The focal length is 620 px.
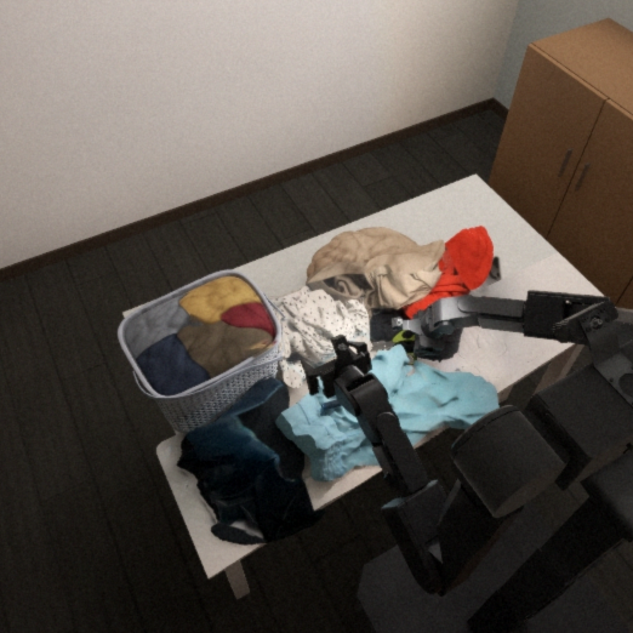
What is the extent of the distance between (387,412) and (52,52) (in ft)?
5.930

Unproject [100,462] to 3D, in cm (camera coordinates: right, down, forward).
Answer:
(-77.2, 52.0, 225.9)

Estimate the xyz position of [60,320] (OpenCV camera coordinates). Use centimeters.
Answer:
(-107.3, 1.6, 262.7)

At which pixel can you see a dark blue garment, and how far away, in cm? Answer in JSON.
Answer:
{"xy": [223, 452], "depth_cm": 145.5}

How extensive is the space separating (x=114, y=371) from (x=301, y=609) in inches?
44.86

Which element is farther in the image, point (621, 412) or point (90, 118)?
point (90, 118)

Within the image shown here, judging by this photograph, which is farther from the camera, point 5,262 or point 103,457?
point 5,262

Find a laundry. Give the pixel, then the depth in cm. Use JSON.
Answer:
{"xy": [197, 337], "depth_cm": 138.5}

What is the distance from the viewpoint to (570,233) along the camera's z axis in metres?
2.686

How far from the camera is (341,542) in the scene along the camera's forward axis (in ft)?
6.875

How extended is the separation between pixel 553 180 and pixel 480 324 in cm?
148.6

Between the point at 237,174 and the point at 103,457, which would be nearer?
the point at 103,457

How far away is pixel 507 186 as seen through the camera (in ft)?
9.637

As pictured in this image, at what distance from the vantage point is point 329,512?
84.83 inches

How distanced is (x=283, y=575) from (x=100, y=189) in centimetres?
171.3

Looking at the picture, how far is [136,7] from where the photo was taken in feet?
7.121

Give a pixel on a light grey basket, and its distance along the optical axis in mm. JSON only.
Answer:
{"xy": [206, 395], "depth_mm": 1400}

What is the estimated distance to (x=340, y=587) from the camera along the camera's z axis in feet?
6.607

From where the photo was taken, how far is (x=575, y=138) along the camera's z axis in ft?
8.026

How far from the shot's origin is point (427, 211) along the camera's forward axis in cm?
197.4

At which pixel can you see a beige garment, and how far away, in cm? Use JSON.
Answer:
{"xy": [395, 278], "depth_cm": 160.3}
